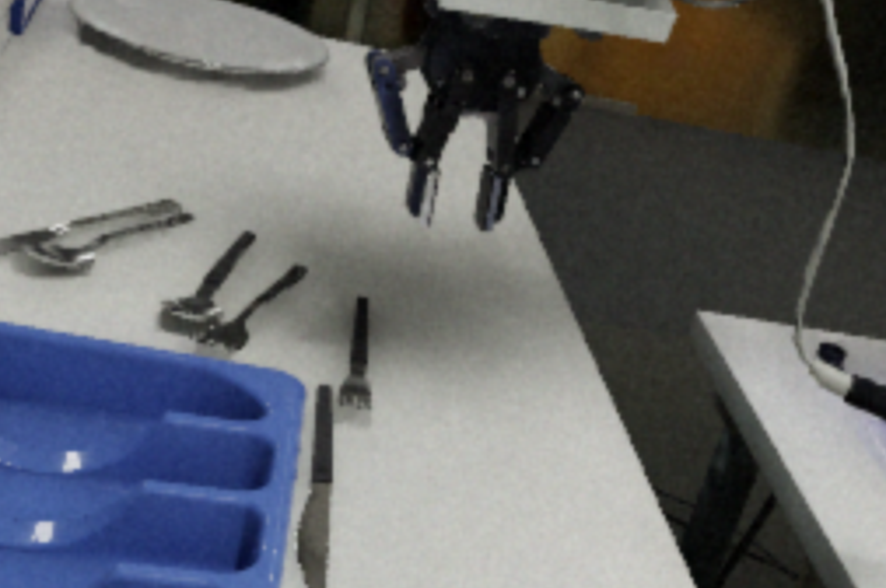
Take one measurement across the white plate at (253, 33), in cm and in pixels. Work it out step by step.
Real size ≈ 27.3 cm
Opposite edges: (66, 4), (328, 56)
Size in pixels = sqrt((328 - 66)^2 + (56 - 4)^2) = 267 px
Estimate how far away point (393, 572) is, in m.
0.714
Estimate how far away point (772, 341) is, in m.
1.087
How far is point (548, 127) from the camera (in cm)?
82.1
